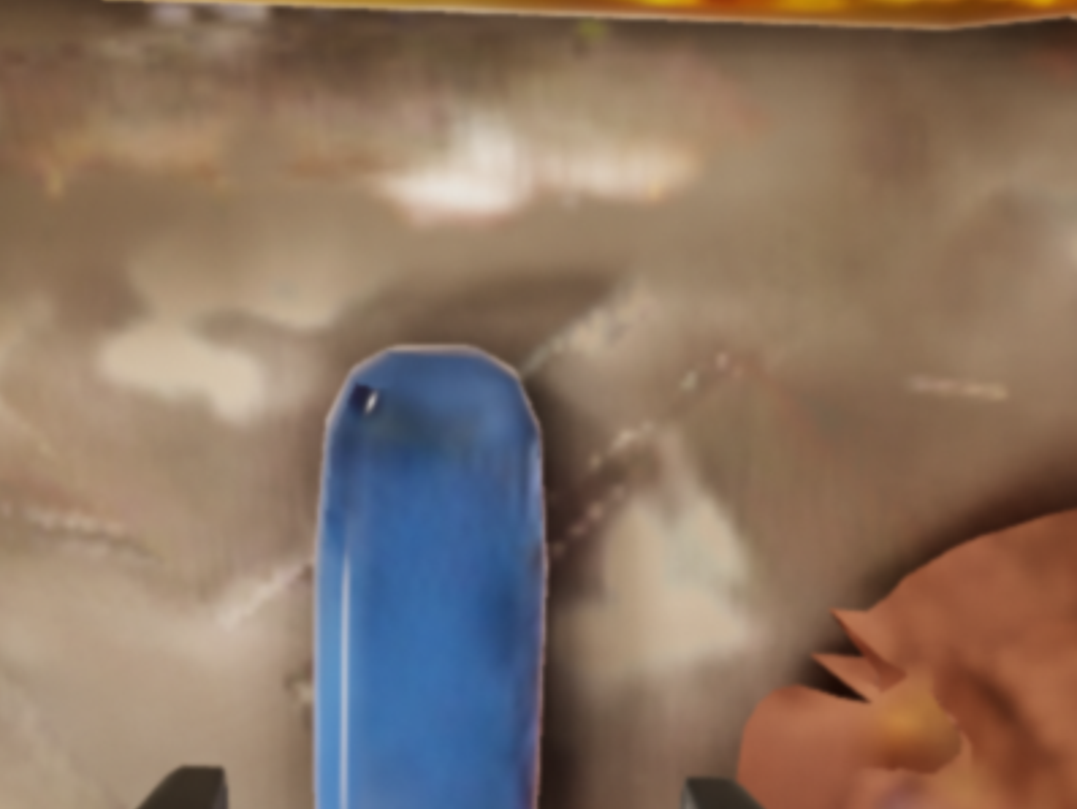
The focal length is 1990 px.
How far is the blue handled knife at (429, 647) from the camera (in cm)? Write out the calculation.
Real span ≈ 1.5 cm
Edges: (314, 647), (541, 647)
Span in pixels = 541 - 314 = 227 px
Depth = focal length * real span / span in pixels = 1990 * 1.5 / 227 = 13.1 cm
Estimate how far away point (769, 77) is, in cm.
13.2
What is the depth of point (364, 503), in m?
0.130
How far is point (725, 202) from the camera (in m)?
0.135
